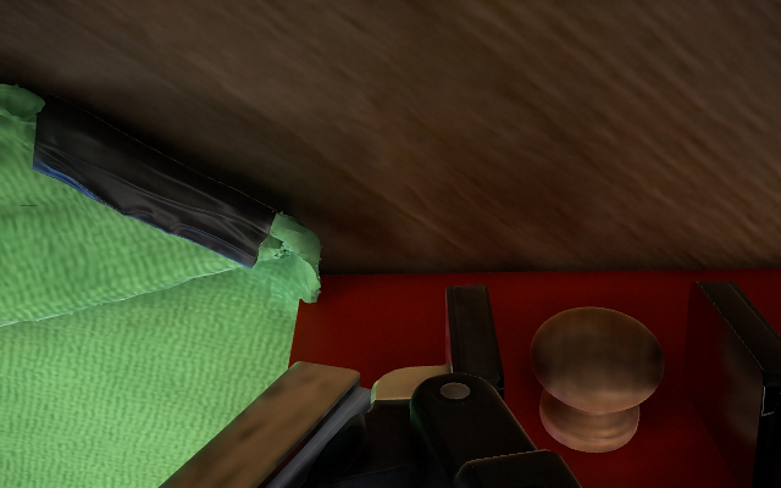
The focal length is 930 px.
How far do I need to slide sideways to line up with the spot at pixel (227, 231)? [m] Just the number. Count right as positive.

-0.069

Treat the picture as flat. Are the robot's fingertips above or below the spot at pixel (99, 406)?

Above

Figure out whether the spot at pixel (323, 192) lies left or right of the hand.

left

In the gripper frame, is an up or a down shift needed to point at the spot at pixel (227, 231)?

up

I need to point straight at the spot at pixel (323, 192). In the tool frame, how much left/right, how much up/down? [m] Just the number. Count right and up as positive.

-0.051, 0.015

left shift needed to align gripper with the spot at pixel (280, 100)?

Yes

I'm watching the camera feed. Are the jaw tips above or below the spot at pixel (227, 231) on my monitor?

Below

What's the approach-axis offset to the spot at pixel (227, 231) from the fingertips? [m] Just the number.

0.018

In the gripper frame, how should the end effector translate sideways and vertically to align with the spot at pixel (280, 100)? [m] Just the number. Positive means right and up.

-0.058, 0.037

